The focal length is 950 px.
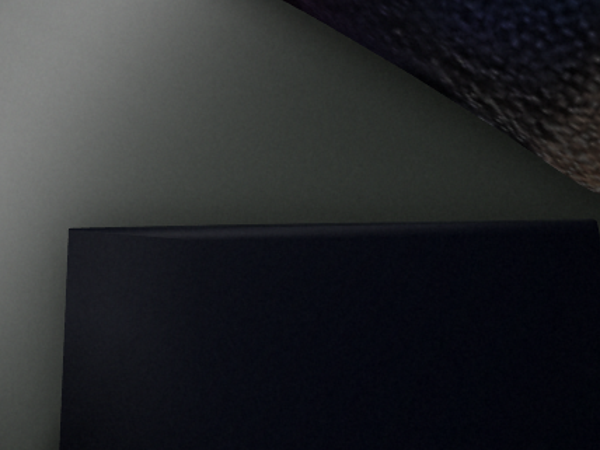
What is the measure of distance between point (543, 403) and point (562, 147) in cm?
3.1

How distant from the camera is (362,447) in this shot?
10.9cm

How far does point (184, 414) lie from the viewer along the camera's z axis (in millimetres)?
111

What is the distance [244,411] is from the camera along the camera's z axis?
0.11m

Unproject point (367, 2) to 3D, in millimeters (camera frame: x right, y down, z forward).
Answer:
(8, -27, 113)

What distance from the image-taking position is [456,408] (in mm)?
109

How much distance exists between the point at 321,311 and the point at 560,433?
0.03m

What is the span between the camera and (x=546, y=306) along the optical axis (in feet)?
0.36

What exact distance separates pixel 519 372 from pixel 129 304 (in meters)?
0.05

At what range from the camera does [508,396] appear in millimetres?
109

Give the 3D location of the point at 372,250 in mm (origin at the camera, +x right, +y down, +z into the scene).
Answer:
(9, 3, 113)

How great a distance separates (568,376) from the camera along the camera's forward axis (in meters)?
0.11

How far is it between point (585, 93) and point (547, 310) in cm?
2.6

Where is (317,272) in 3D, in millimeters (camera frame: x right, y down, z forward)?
(2, 6, 113)

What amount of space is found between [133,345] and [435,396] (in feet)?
0.12

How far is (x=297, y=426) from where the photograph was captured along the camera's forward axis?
0.359 feet

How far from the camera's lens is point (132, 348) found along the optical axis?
0.371ft

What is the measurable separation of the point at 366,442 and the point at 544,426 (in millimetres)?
20
